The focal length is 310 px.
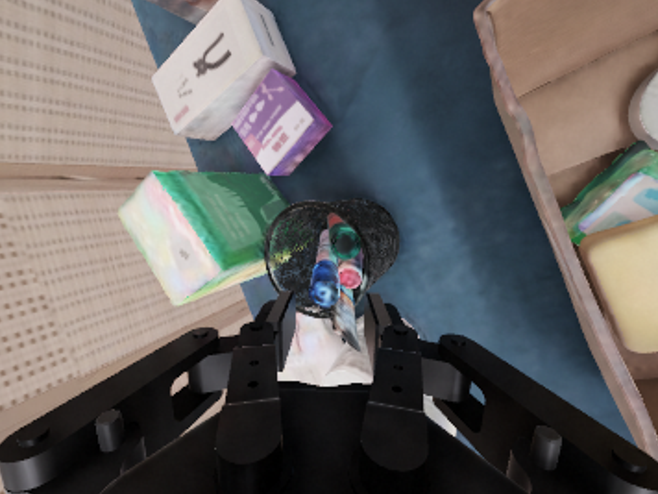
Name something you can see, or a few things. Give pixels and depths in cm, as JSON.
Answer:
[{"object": "purple small box", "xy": [278, 119], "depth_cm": 28.4}, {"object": "white box", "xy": [222, 45], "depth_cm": 27.6}]

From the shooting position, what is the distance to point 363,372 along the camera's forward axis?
0.759 feet

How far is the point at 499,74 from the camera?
0.109 m

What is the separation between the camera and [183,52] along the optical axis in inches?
11.68

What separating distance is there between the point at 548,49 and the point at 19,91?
2.992 ft

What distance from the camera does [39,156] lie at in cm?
69.8

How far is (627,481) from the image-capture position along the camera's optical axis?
58mm

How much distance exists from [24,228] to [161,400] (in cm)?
85.3

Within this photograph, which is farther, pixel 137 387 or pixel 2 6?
pixel 2 6

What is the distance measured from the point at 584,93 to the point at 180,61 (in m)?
0.332

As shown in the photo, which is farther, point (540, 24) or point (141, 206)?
point (141, 206)

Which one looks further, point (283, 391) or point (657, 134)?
point (657, 134)

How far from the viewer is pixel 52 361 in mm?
660

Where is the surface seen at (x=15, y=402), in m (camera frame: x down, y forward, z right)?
(0.309, 0.599, -0.623)

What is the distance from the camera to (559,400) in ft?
0.259

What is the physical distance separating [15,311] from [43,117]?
422 mm

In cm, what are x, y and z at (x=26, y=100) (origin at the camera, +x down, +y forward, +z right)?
(-30.5, 65.0, -63.7)

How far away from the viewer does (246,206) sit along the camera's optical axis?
27.9cm
